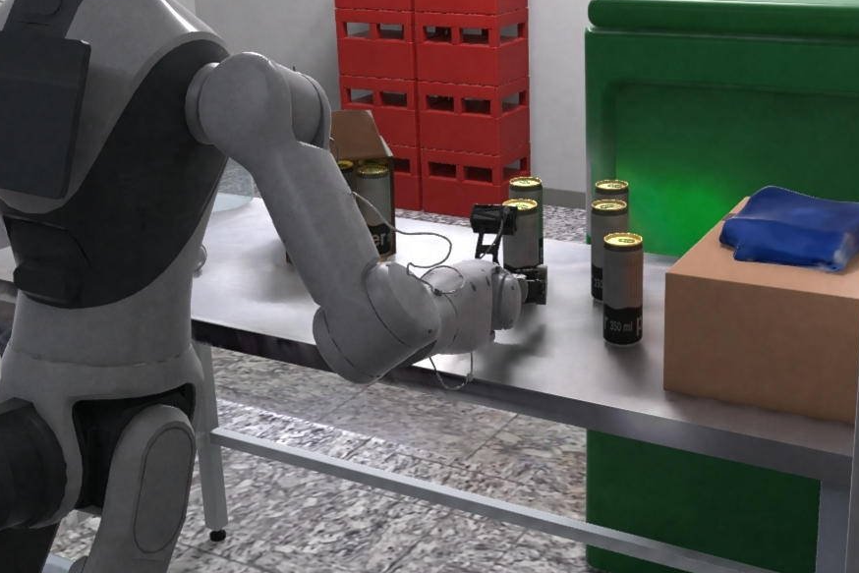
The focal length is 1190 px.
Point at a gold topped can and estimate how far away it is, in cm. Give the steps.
Pixel: (623, 283)
Endpoints: (623, 232), (623, 346)
Span in the image = 346 − 232 = 114 px
Real span ≈ 16.2 cm
Distance from the camera = focal length × real span / span in the image = 1190 × 16.2 / 114 = 169.1 cm
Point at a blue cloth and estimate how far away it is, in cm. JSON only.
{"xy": [797, 226], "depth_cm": 157.3}
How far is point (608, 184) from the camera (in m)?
1.974
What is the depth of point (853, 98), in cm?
212.1
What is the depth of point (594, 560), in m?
2.626
